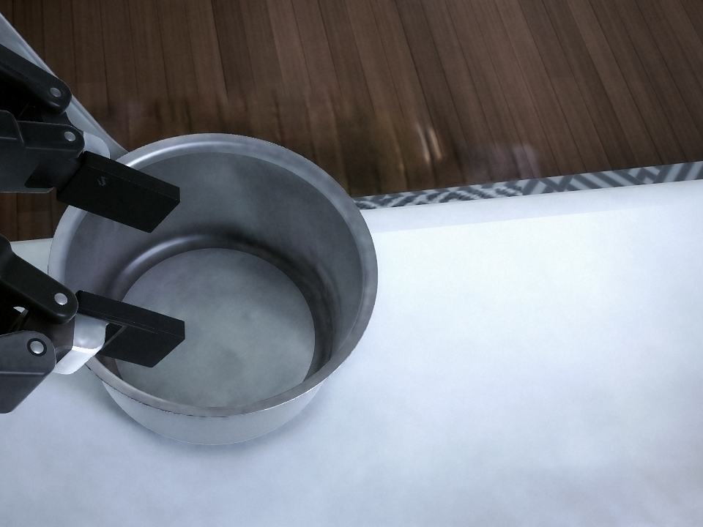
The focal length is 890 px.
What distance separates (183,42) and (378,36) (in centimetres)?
40.9

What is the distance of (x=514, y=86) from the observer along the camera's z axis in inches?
73.65

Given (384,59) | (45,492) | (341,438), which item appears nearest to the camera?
(45,492)

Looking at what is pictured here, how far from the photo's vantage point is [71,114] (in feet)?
1.472

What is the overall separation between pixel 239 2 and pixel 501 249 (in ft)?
4.832

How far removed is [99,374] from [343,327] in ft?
0.440

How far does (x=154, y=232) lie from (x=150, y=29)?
55.82 inches

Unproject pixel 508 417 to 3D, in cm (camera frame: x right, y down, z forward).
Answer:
(8.7, 8.6, 49.5)

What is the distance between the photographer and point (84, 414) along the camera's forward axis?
0.461m

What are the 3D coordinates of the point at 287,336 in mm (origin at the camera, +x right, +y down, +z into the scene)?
(-36, 41, 495)

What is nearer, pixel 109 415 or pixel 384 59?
pixel 109 415

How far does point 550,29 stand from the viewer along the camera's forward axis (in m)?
1.972

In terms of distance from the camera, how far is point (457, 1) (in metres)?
1.975

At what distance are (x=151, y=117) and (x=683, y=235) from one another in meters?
1.294

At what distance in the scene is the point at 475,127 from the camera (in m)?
1.797

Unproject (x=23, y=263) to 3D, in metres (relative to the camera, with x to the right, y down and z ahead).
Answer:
(-0.096, 0.000, 0.259)

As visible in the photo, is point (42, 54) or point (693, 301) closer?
point (693, 301)

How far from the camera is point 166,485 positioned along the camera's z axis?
449 millimetres

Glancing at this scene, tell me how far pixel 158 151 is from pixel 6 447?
0.168 m

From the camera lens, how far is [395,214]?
0.555m

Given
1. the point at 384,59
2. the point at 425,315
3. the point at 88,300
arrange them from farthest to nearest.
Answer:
the point at 384,59, the point at 425,315, the point at 88,300

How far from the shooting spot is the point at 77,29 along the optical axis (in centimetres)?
177.9
